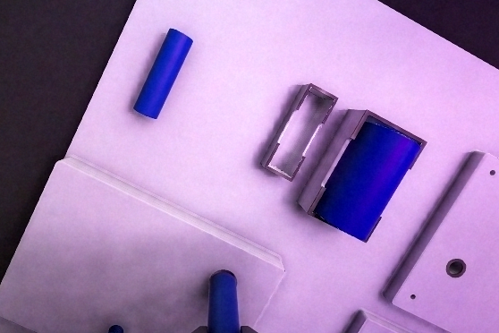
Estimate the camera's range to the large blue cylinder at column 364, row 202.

Depth: 14.0 centimetres.

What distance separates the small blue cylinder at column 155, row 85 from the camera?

It's roughly 15.0 centimetres from the lens.

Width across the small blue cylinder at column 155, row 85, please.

The small blue cylinder at column 155, row 85: about 1.4 centimetres.

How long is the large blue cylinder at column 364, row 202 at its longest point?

Estimated 5.8 centimetres.

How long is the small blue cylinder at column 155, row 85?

My estimate is 4.9 centimetres.

